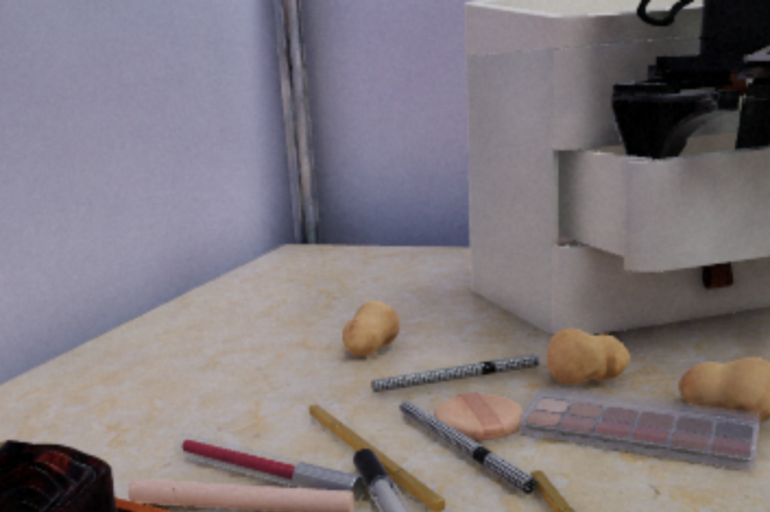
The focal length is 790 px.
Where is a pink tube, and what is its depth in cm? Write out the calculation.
Location: (345, 497)
Edge pixels: (172, 493), (352, 504)
Size in pixels = √((352 − 172)² + (504 − 493)²) = 180 px
Physical size ≈ 10.4 cm
Distance = focal length × physical size ÷ size in pixels = 790 × 10.4 ÷ 180 = 45.6 cm
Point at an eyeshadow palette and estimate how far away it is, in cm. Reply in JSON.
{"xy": [679, 425], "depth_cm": 46.3}
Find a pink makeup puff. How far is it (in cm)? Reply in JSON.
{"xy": [487, 415], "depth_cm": 50.5}
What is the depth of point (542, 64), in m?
0.617
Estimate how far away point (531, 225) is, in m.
0.673
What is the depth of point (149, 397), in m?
0.614
